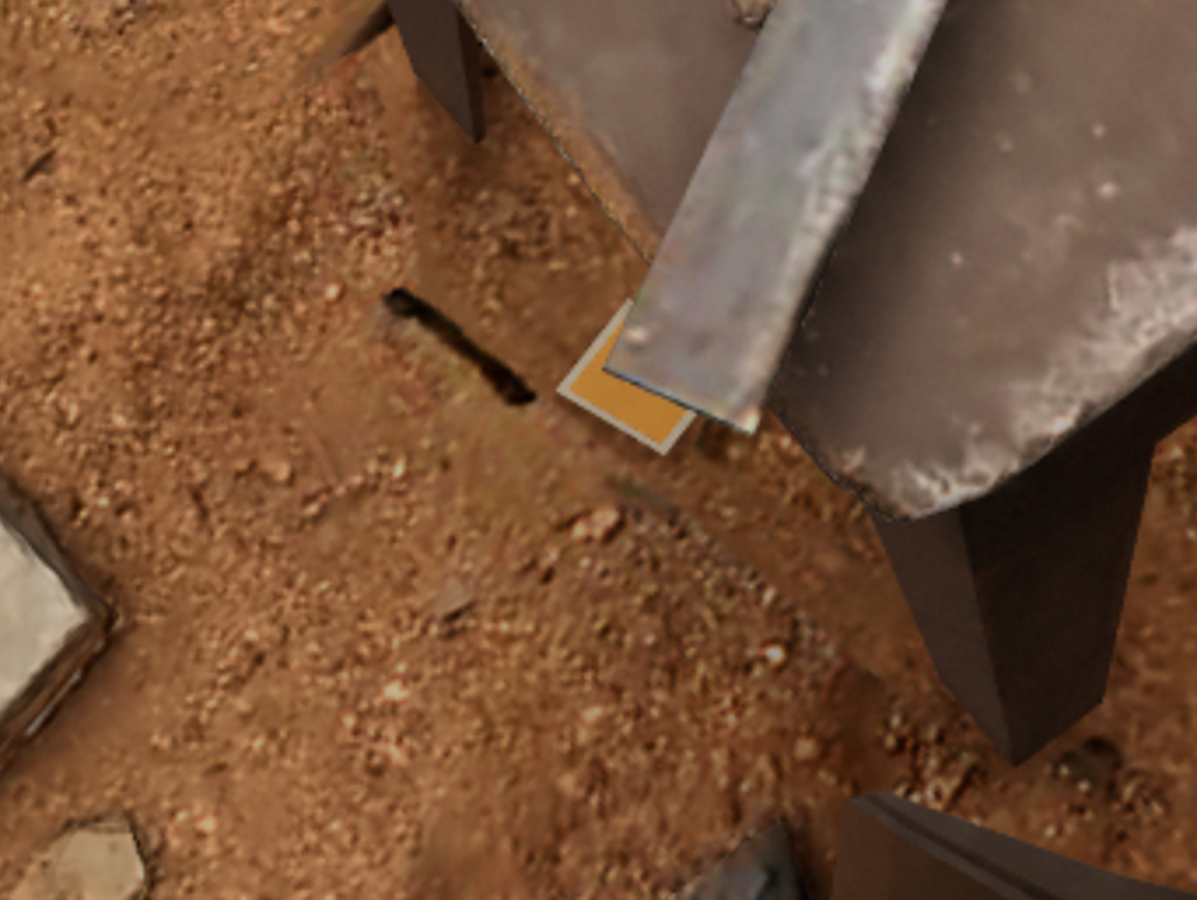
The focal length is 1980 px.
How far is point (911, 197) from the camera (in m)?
0.27
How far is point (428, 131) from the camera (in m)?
0.73
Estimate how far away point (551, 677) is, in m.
0.70
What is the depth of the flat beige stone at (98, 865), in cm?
70.4
